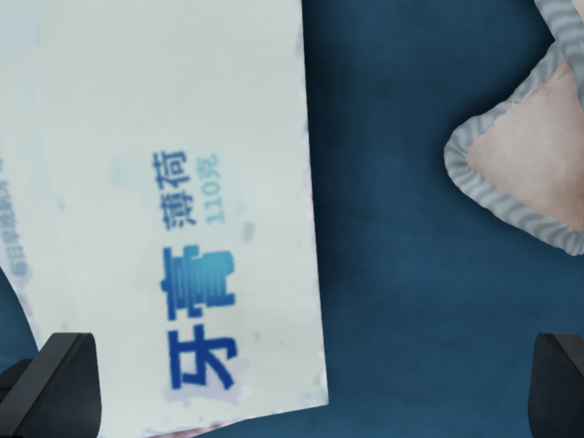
Looking at this photo, what's the depth of the point at (362, 25)?
~19.5 centimetres
Give me the depth of the point at (78, 314).
~18.5 centimetres
The point at (78, 314) and the point at (362, 25): distance?
~10.5 centimetres
Find the distance between the point at (257, 22) and the camera.
~16.9 centimetres
what is distance of the point at (194, 406) to the camera
~19.5 centimetres
distance from camera to the point at (299, 265)?
~18.4 centimetres
